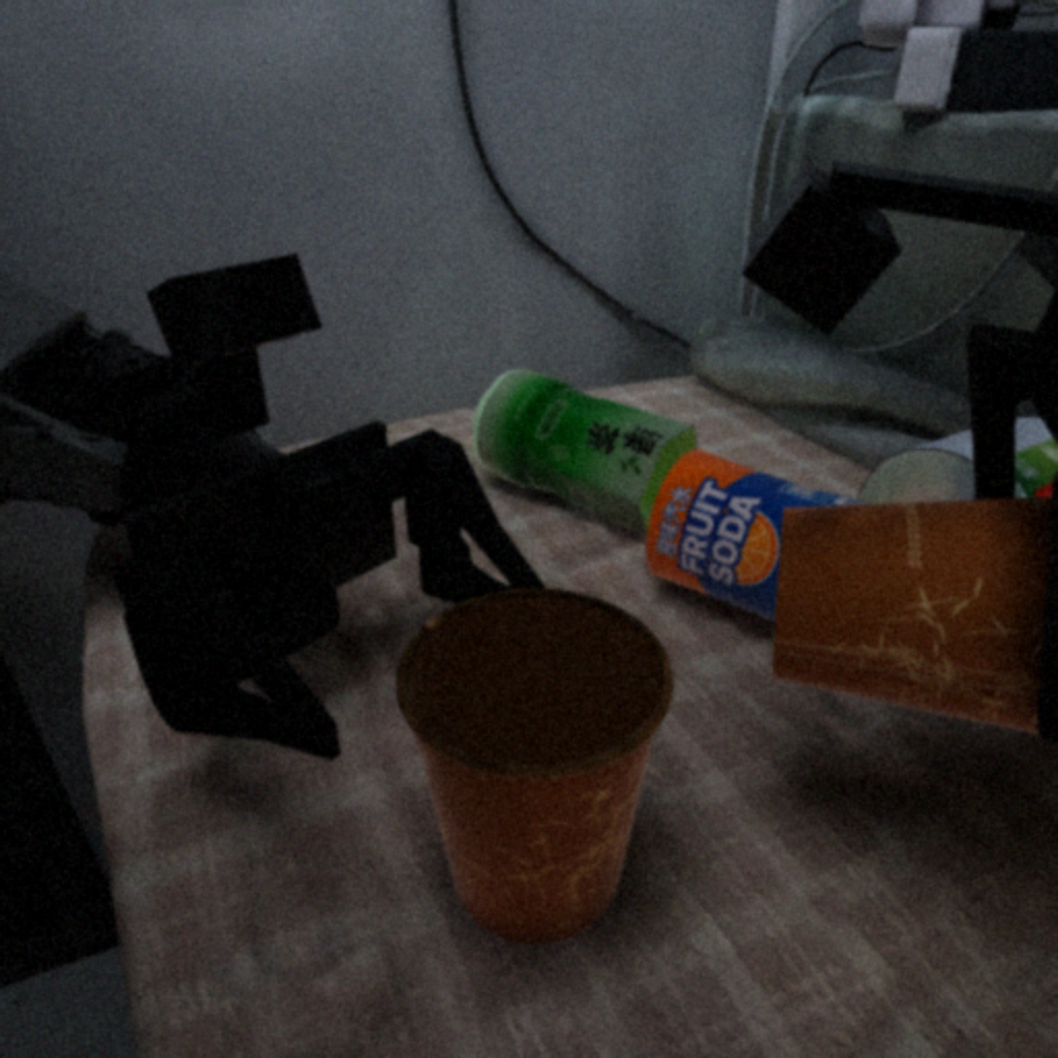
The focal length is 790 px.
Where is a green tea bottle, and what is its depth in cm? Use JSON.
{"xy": [523, 428], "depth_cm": 44.2}
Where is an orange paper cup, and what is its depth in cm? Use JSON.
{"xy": [525, 718], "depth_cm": 26.6}
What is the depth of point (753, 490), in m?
0.347
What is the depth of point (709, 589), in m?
0.363
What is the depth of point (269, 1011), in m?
0.219
